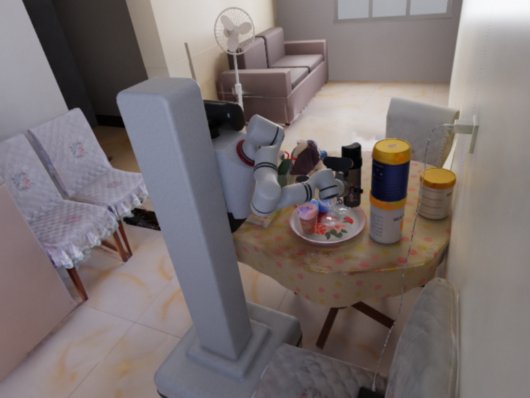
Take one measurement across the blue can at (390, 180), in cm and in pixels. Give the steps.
Real size ≈ 12.1 cm
Endpoints: (371, 179), (407, 181)
Apparent size = √((407 − 371)² + (181 − 179)²) = 36 px
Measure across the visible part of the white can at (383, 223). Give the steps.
Real size ≈ 12.1 cm
Endpoints: (369, 223), (402, 225)
Apparent size = √((402 − 369)² + (225 − 223)²) = 33 px
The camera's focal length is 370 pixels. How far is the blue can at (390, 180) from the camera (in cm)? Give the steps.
Depth = focal length × real size ÷ apparent size = 370 × 12.1 ÷ 36 = 124.4 cm
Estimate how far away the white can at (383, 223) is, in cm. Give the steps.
Depth = focal length × real size ÷ apparent size = 370 × 12.1 ÷ 33 = 135.7 cm
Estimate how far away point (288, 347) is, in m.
1.41
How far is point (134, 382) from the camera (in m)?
1.89
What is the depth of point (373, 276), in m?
1.32
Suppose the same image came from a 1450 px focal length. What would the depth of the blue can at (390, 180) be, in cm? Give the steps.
Depth = focal length × real size ÷ apparent size = 1450 × 12.1 ÷ 36 = 487.4 cm
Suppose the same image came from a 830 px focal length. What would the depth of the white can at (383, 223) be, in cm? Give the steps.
Depth = focal length × real size ÷ apparent size = 830 × 12.1 ÷ 33 = 304.3 cm
